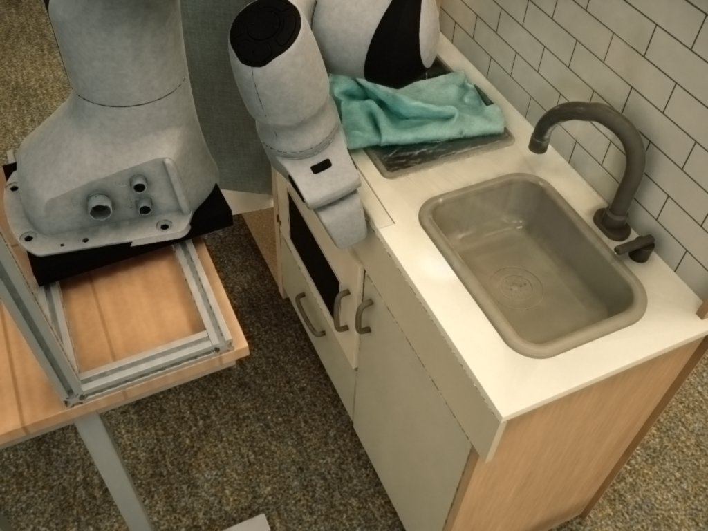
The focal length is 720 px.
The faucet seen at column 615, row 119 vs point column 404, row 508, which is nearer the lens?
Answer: The faucet seen at column 615, row 119
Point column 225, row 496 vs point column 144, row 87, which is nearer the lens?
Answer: Point column 144, row 87
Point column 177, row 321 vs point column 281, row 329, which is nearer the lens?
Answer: Point column 177, row 321
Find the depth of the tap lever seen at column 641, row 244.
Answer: 761 millimeters
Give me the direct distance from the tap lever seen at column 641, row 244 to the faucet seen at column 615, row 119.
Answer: 137 millimeters
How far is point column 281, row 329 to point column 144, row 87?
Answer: 755 millimeters
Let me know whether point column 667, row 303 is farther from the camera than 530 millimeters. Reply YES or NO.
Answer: YES
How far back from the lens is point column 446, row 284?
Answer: 751 millimeters
